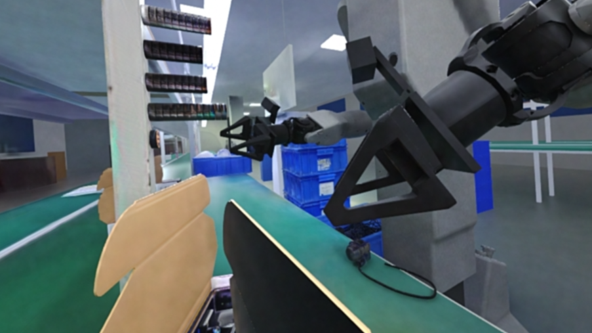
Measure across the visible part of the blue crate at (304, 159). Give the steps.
Real span ≈ 17.0 cm
Edge pixels: (314, 147), (315, 173)
Span in the image = √((315 - 314)² + (173 - 147)²) = 26 px
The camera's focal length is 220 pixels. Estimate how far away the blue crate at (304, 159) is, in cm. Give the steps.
Distance from the camera = focal length × real span / span in the image = 220 × 17.0 / 26 = 143.8 cm
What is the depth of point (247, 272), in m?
0.150
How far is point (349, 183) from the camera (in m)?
0.150
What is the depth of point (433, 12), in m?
0.471
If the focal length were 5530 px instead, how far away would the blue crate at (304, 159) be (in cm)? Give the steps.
Distance from the camera = focal length × real span / span in the image = 5530 × 17.0 / 26 = 3615.8 cm
